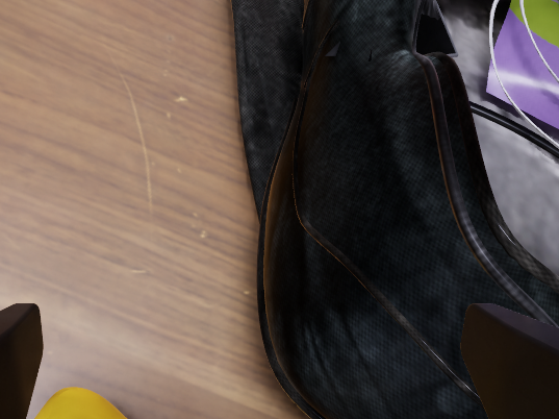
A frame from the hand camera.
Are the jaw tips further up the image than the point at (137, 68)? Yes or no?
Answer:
No.
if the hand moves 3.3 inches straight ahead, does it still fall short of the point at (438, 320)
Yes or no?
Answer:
no
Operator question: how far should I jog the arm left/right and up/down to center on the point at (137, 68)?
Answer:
Move 1.6 inches left and 1.2 inches up to align with the point at (137, 68).
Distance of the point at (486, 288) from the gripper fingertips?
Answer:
I'd put it at 3.8 inches.
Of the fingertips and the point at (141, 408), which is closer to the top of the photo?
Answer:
The fingertips are closer to the top edge than the point at (141, 408).
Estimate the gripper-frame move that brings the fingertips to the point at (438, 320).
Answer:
Using the gripper's own axes, the move from the fingertips to the point at (438, 320) is 2.5 inches right, 1.3 inches down and 2.4 inches forward.
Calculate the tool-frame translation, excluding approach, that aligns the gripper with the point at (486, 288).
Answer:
The in-plane displacement from the gripper axis to the point at (486, 288) amounts to 2.9 inches right and 0.8 inches down.
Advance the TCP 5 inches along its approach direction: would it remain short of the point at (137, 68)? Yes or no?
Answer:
yes
